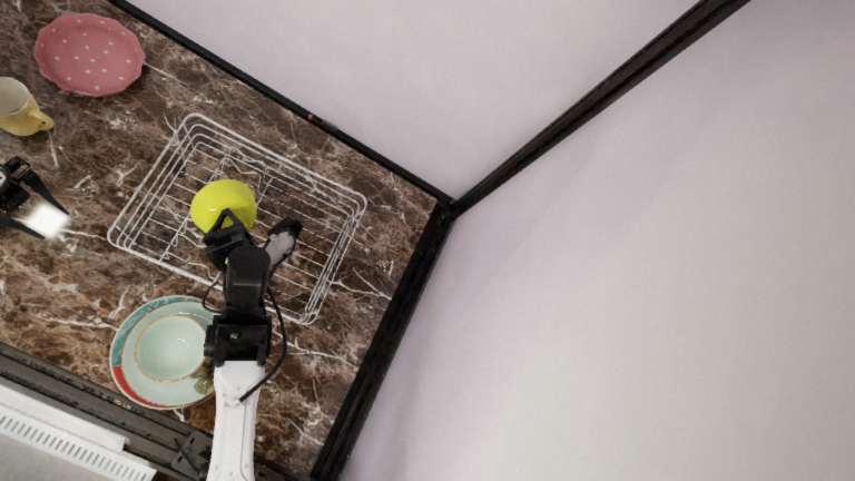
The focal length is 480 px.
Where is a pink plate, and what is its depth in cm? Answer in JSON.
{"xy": [79, 56], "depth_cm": 102.2}
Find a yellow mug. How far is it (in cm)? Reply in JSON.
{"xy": [17, 119], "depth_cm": 88.4}
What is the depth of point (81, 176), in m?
0.972
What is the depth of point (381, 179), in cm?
120.8
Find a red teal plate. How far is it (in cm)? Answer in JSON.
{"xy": [121, 333], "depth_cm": 90.7}
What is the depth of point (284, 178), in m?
1.120
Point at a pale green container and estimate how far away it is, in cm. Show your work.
Location: (183, 339)
Endpoints: (169, 315), (169, 381)
Size in pixels = 381 − 315 = 66 px
True size ≈ 12.0 cm
Depth = focal length × true size ÷ size in pixels = 480 × 12.0 ÷ 66 = 87.3 cm
